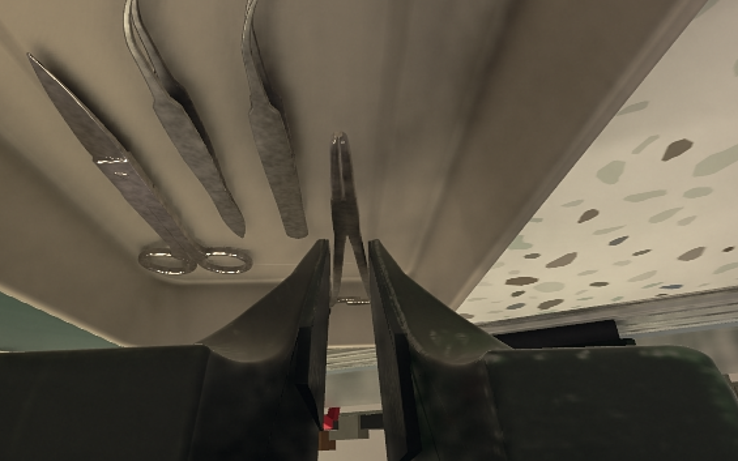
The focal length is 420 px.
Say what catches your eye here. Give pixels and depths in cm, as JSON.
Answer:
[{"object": "silver tweezers", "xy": [212, 178], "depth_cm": 14.3}, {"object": "silver surgical clamp", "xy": [348, 218], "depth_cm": 11.1}, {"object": "silver instrument", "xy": [278, 163], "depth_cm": 13.6}, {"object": "silver scissors", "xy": [88, 126], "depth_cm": 12.0}]

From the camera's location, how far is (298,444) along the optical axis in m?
0.079

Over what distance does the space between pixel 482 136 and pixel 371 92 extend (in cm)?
3.5

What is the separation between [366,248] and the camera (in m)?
0.210

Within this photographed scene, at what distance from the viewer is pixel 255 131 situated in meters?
0.120

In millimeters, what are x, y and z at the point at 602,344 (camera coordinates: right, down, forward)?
(202, 98, 356)

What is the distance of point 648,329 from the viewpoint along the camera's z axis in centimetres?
40.5

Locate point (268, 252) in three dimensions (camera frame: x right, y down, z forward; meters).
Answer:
(-0.050, 0.011, 0.209)

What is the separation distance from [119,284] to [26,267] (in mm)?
58

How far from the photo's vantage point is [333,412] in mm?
1282

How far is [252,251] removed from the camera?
207 mm

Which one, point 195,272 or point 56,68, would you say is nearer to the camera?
point 56,68

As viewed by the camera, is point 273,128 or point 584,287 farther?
point 584,287

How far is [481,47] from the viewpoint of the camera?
108mm

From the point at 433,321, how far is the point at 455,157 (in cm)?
8.1

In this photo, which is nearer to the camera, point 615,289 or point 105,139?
point 105,139

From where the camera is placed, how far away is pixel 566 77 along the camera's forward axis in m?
0.081

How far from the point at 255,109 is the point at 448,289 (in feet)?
0.347
